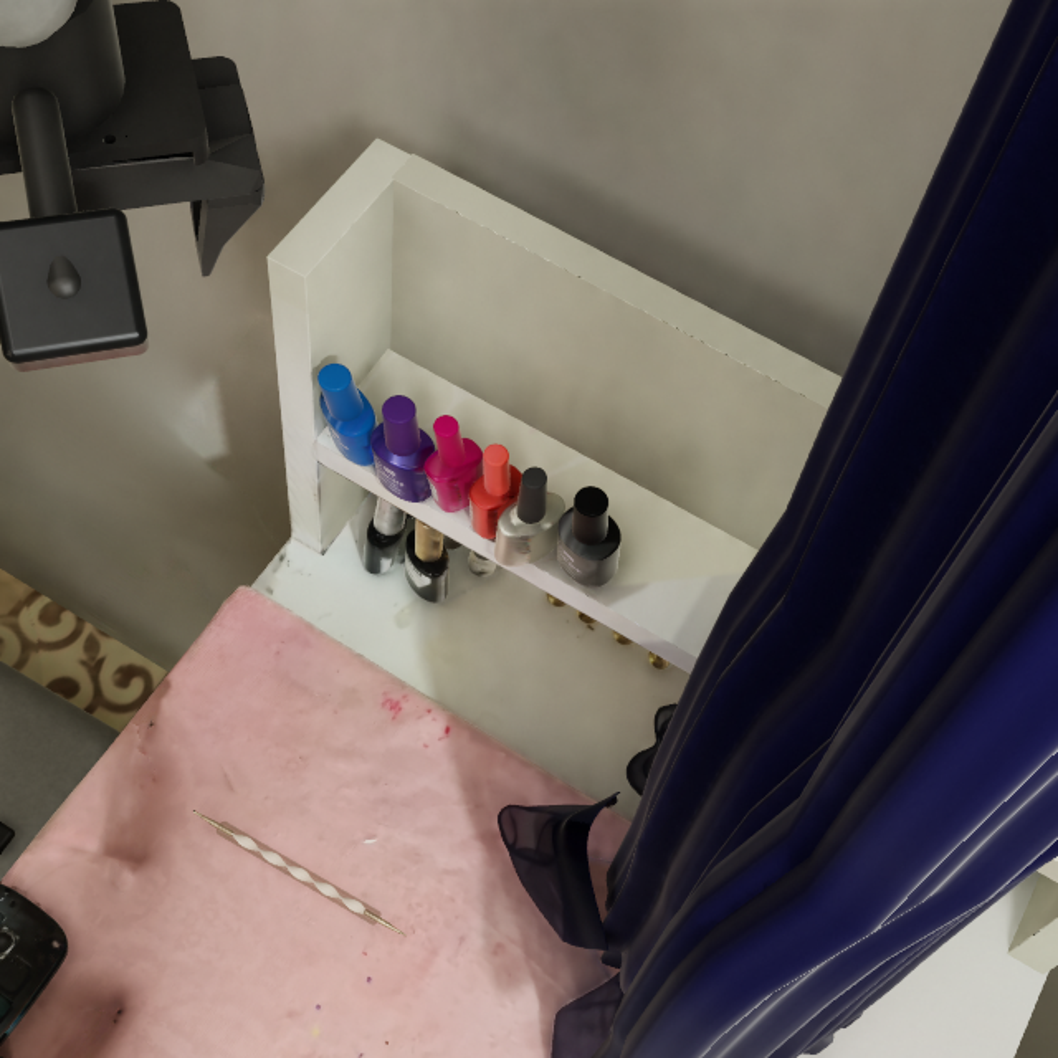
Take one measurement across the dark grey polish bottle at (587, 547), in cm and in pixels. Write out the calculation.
True span: about 3.0 cm
Edges: (557, 543), (619, 552)
Span in the image = sqrt((619 - 557)^2 + (552 - 543)^2) = 63 px
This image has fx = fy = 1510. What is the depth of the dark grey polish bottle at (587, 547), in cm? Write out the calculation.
Depth = focal length * true span / span in the image = 1510 * 3.0 / 63 = 71.9 cm
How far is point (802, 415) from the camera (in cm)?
66.3
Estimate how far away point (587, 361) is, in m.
0.719
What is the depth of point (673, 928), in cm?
46.2
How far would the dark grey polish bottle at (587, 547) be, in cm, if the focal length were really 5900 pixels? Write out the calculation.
Depth = focal length * true span / span in the image = 5900 * 3.0 / 63 = 281.0 cm
